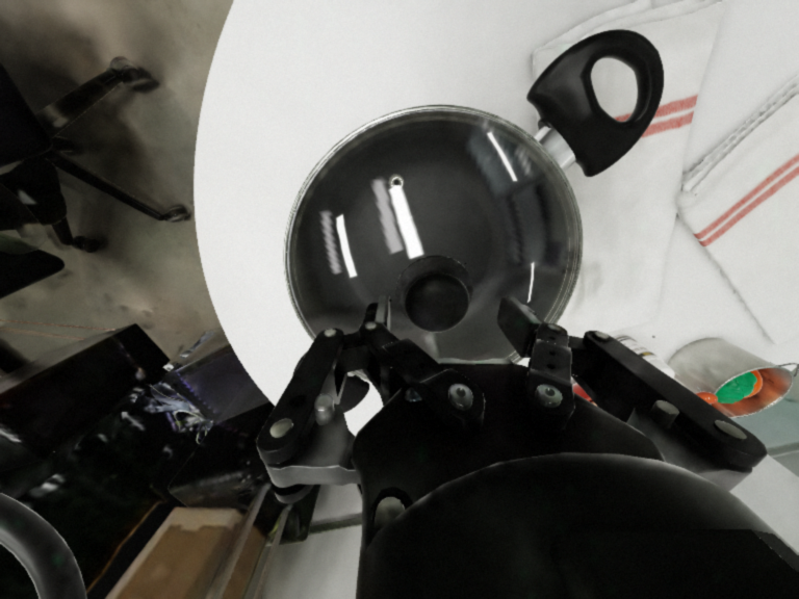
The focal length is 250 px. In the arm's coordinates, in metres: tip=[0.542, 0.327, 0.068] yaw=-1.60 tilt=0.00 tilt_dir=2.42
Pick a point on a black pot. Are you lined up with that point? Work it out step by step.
Black pot: pixel (595, 146)
Going straight down, the gripper lands at: (437, 290)
Gap right in the picture ≈ 0.103 m
Gap up in the picture ≈ 0.099 m
Picture right, in the arm's axes = (cos(yaw), sin(yaw)) = (cos(-1.60), sin(-1.60)) = (-0.029, -1.000)
Picture up, in the arm's axes = (-sin(yaw), cos(yaw)) = (1.000, -0.029)
Move = gap right × picture right + gap up × picture up = 0.103 × (-0.029, -1.000) + 0.099 × (1.000, -0.029) = (0.096, -0.106) m
Goal = tip + move = (0.542, 0.327) + (0.096, -0.106) = (0.638, 0.221) m
Length of the move = √(0.096² + (-0.106)²) = 0.143 m
Lined up (within 0.02 m)? 0.143 ≥ 0.02, so no
